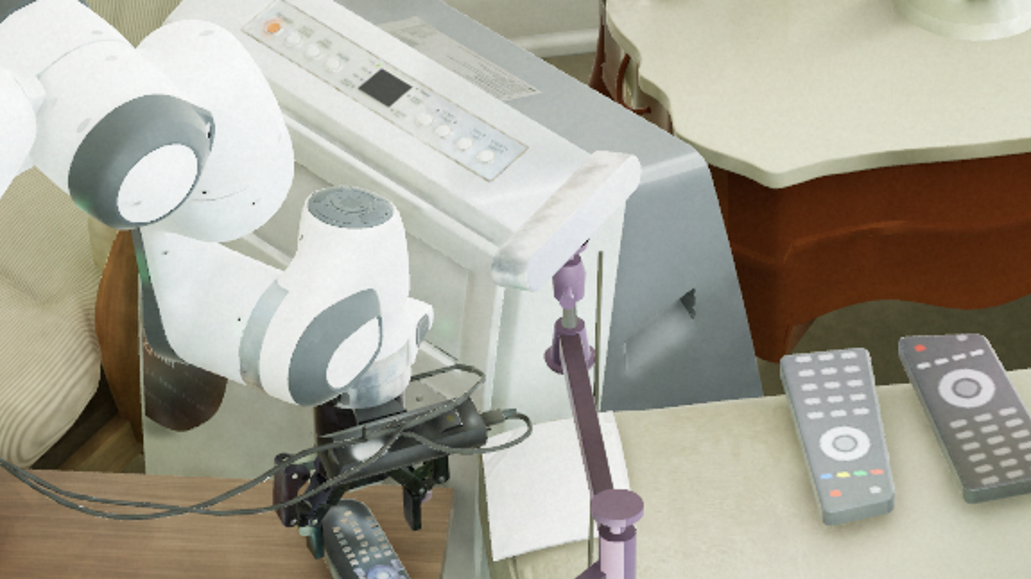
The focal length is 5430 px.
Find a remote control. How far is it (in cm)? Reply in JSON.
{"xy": [836, 472], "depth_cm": 439.1}
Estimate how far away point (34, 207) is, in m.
5.149
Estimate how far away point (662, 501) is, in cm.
440.9
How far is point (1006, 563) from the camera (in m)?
4.404
